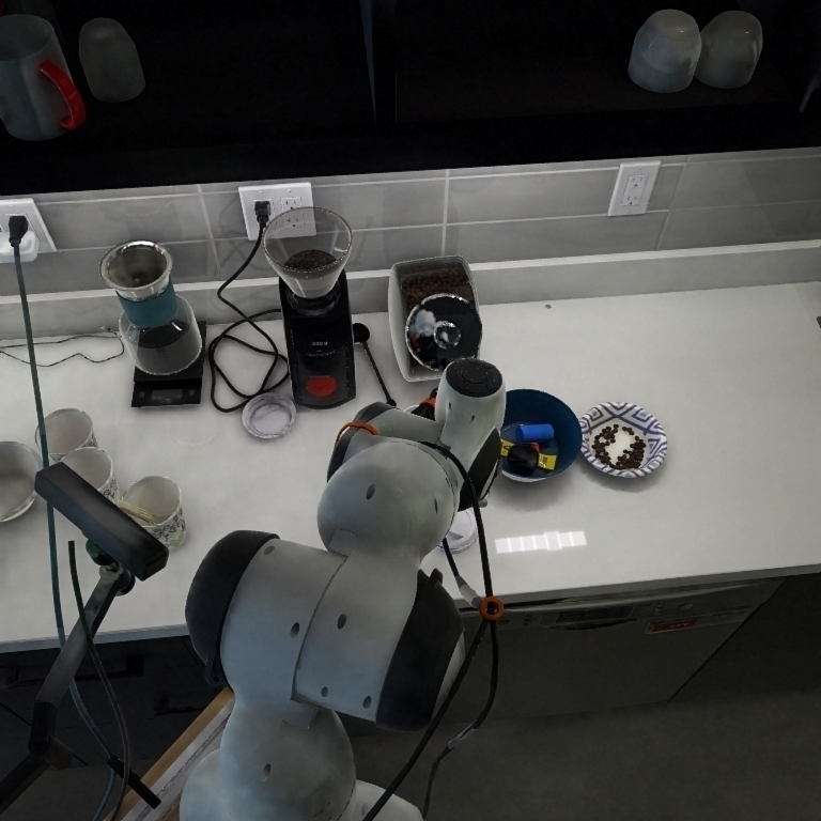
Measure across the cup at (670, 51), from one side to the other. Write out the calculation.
True size ≈ 7.1 cm
Opposite edges: (634, 42), (697, 58)
Size in the image = √((697 − 634)² + (58 − 42)²) = 65 px
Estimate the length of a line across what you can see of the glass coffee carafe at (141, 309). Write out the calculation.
True size ≈ 10.8 cm
Opposite edges: (119, 318), (179, 296)
Size in the image = √((179 − 119)² + (318 − 296)²) = 64 px
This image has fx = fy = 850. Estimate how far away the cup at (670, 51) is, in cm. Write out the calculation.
Distance from the camera = focal length × true size / size in the image = 850 × 7.1 / 65 = 92.8 cm
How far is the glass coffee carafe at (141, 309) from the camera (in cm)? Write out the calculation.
Distance from the camera = focal length × true size / size in the image = 850 × 10.8 / 64 = 143.4 cm
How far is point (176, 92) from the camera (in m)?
0.94
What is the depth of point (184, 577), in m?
1.32
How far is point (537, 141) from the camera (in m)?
0.93
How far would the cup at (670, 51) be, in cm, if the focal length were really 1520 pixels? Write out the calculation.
Distance from the camera = focal length × true size / size in the image = 1520 × 7.1 / 65 = 166.0 cm
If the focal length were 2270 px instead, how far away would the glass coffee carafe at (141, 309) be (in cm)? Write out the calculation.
Distance from the camera = focal length × true size / size in the image = 2270 × 10.8 / 64 = 383.1 cm
